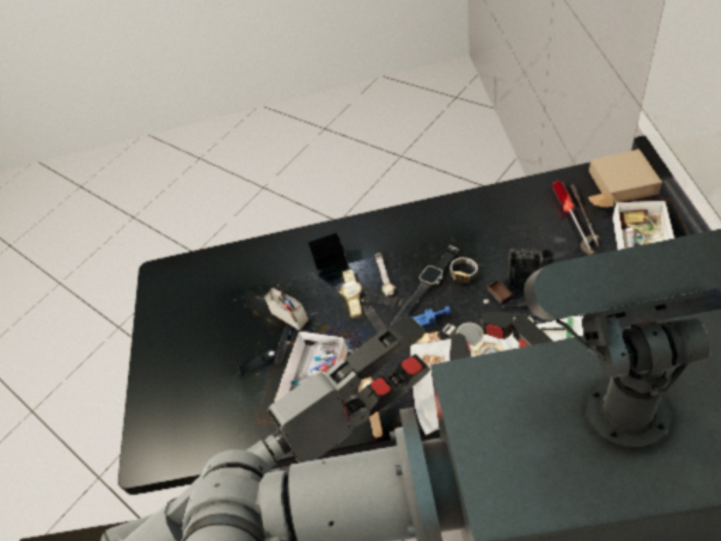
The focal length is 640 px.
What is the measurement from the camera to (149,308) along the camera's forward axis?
1.544 meters

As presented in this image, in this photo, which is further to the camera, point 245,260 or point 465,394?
point 245,260

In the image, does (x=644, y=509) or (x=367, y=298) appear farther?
(x=367, y=298)

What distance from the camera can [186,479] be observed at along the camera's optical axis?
4.125 feet

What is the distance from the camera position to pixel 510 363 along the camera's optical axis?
652mm

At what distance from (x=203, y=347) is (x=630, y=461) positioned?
1.052 metres

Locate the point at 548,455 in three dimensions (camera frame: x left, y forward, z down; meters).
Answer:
(-0.166, 0.589, 0.165)

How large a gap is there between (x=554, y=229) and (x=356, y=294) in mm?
472

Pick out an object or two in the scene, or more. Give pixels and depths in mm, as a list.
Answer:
- white box (655, 208): 1465 mm
- brown cardboard box (626, 177): 1519 mm
- black smartwatch (432, 280): 1450 mm
- black box (325, 253): 1481 mm
- black tool stand (547, 260): 1351 mm

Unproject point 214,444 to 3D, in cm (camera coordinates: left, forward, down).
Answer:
(29.9, 128.9, 35.7)

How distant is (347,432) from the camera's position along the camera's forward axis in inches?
46.18

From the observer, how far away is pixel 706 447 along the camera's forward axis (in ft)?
1.888

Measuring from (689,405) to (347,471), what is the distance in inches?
12.62

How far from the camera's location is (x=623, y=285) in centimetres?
50.2

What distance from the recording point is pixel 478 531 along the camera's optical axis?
1.823 ft

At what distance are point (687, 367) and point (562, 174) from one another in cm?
105.1

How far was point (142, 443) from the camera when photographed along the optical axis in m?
1.314

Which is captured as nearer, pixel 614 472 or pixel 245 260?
pixel 614 472
